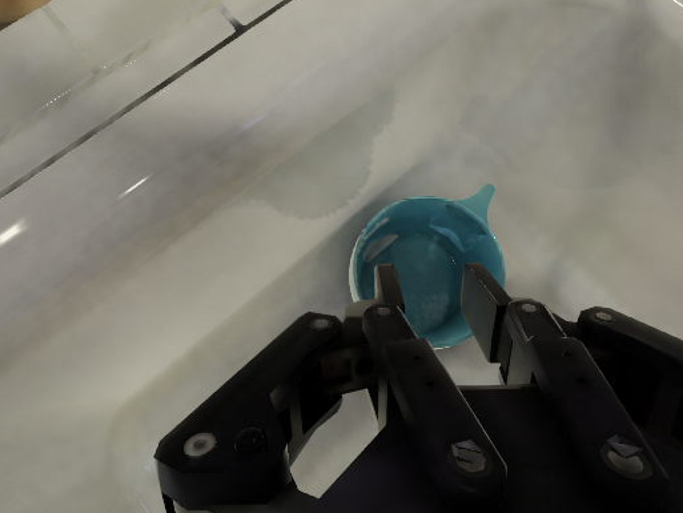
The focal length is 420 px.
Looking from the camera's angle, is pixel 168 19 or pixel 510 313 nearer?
pixel 510 313

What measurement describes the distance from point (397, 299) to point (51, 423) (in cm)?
19.0

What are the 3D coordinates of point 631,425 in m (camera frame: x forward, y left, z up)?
(0.075, -0.051, -0.030)

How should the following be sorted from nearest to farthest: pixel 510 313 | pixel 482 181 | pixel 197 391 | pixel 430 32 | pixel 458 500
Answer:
1. pixel 458 500
2. pixel 510 313
3. pixel 430 32
4. pixel 197 391
5. pixel 482 181

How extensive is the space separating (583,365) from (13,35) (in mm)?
209

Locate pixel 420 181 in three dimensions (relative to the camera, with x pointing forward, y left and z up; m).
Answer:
(0.329, -0.061, 0.058)

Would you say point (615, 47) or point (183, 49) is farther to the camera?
point (615, 47)

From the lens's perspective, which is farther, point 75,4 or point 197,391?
point 197,391

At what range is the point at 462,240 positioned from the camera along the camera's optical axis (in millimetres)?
310

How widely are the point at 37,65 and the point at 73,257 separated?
72 mm

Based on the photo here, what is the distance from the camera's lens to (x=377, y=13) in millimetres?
157

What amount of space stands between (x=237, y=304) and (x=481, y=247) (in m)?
0.172

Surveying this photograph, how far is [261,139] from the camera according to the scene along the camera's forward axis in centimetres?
15.3

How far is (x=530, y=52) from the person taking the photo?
205mm

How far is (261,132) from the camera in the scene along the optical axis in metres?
0.152

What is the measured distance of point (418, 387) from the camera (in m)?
0.085

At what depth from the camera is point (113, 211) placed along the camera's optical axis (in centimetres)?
14.1

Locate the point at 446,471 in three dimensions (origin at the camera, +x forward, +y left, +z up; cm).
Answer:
(6.7, -1.7, -3.4)

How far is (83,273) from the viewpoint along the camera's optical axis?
0.143 m

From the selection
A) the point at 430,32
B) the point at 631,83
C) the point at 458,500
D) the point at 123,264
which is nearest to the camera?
the point at 458,500

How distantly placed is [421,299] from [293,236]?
128 millimetres

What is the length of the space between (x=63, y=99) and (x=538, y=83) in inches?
8.58

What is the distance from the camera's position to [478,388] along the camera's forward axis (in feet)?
0.316
